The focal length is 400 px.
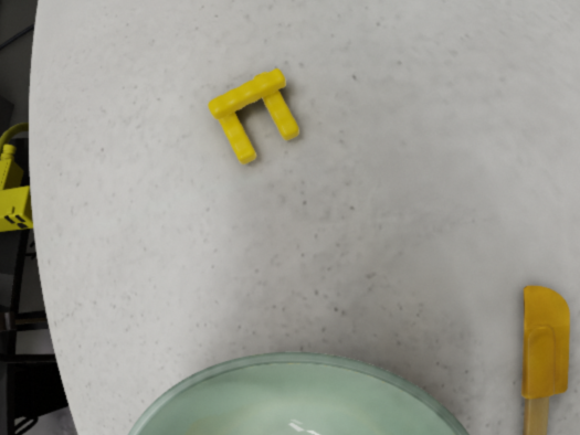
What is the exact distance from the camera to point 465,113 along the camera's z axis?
0.807 ft

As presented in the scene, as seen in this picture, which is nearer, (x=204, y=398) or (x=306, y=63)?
(x=204, y=398)

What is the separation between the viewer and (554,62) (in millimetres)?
250

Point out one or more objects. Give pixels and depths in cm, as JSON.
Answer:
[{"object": "spatula", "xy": [545, 330], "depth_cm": 20.2}]

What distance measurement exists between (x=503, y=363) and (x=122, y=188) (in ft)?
0.888

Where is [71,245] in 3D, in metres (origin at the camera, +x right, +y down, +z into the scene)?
(-0.152, 0.015, 0.252)

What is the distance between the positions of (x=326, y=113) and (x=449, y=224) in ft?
0.342

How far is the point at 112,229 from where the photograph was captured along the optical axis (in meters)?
0.251

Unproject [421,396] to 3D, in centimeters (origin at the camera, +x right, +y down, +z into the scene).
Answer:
(4.8, 6.5, 13.1)

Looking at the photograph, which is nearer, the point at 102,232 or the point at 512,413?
the point at 512,413

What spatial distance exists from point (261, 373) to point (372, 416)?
0.232 feet

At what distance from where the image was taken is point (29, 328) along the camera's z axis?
0.366 metres

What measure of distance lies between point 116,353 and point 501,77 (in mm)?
323

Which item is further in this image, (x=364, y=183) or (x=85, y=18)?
(x=85, y=18)

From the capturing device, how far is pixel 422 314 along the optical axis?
22.1 cm

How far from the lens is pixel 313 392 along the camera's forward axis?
195 mm

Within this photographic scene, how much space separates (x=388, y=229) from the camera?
23.4 centimetres

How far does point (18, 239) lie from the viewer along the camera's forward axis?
34.4 centimetres
